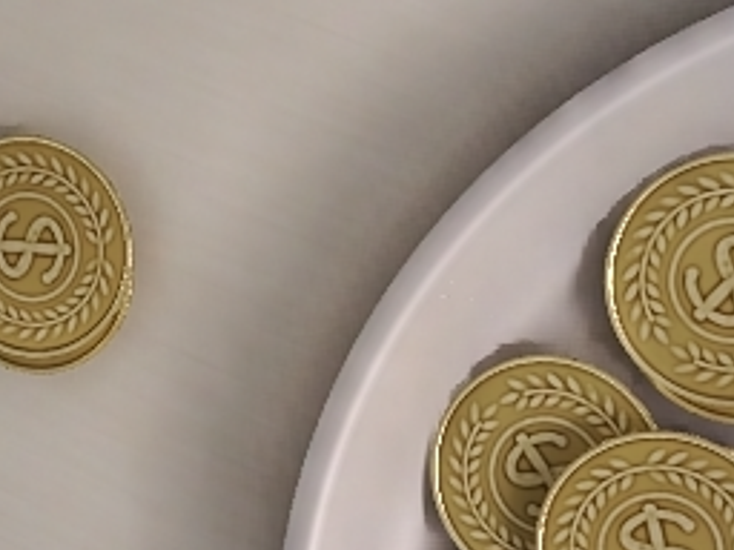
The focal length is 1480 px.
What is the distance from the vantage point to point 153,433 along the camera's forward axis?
231 millimetres

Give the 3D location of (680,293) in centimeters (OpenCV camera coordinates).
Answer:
(4.2, 0.3, 20.0)

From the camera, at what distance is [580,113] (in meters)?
0.189

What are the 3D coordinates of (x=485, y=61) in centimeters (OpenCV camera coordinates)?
(1.7, -3.0, 21.0)

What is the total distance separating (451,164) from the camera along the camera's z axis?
213 millimetres

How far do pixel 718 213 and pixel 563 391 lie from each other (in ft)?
0.105

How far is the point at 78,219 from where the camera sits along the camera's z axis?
8.91 inches

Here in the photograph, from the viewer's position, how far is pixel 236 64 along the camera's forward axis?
22.1 cm

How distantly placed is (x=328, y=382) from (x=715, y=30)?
78mm

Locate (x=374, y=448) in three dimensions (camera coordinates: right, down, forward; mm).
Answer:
(1, 24, 207)

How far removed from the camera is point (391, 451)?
0.210 metres

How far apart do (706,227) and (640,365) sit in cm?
2.1

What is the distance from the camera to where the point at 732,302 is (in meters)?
0.198

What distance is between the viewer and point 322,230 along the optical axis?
220mm

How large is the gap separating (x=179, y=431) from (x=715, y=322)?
0.277ft

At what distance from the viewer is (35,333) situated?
0.756 ft
